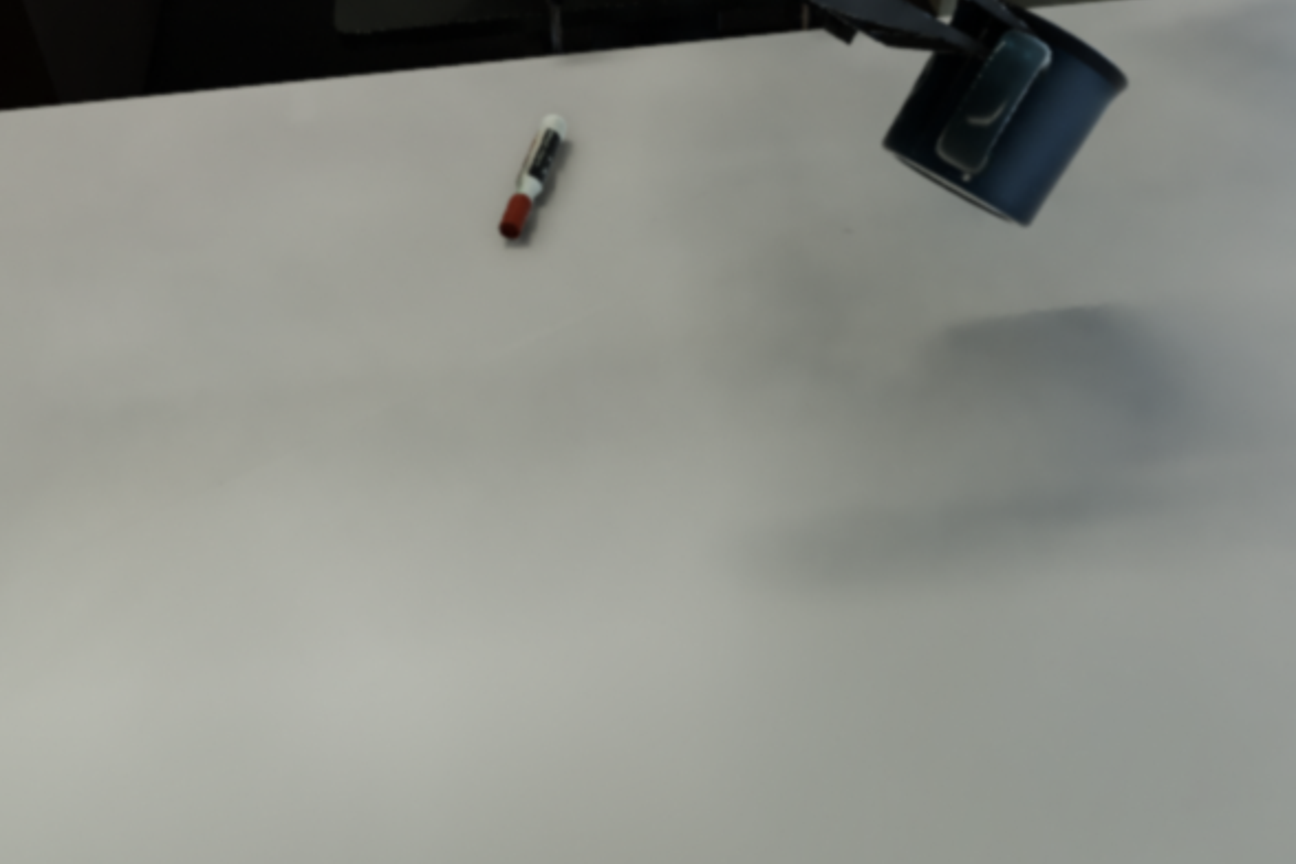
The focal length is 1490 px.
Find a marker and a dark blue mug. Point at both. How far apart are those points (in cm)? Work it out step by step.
Marker: at (532, 181), depth: about 99.5 cm
Dark blue mug: at (968, 133), depth: about 75.2 cm
Difference across the image: about 22.9 cm
Depth difference = 99.5 - 75.2 = 24.3 cm
Straight-line distance = sqrt(difference across the image^2 + depth difference^2) = sqrt(22.9^2 + 24.3^2) = 33.4 cm
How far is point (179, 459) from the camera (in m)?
0.854
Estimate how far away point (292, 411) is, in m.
0.877
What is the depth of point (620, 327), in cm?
91.3
